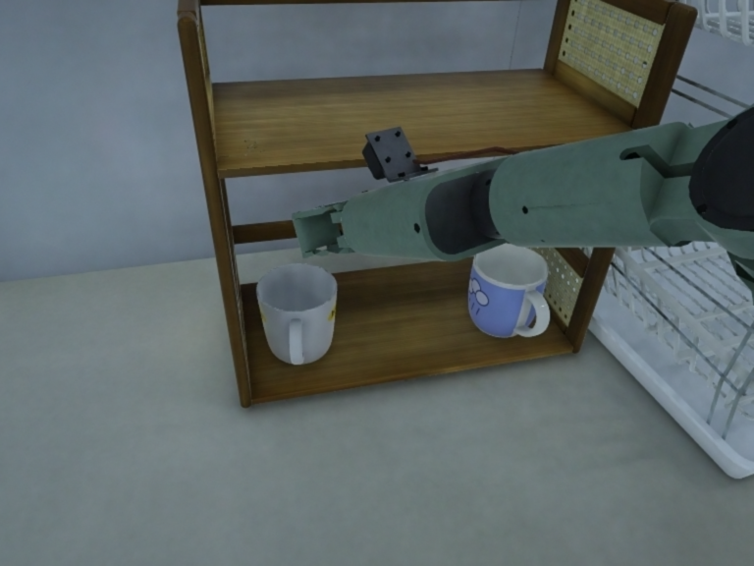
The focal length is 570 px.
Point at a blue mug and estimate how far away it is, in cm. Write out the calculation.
Location: (496, 292)
Opposite edges: (468, 291), (543, 289)
Apparent size = √((543 − 468)² + (291 − 289)²) = 75 px
Physical size ≈ 8.5 cm
Distance = focal length × physical size ÷ apparent size = 570 × 8.5 ÷ 75 = 64.6 cm
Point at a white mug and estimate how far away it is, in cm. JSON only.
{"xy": [305, 304], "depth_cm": 66.0}
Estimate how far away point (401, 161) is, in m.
0.369
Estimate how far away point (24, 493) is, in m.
0.511
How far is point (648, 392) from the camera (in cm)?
63.4
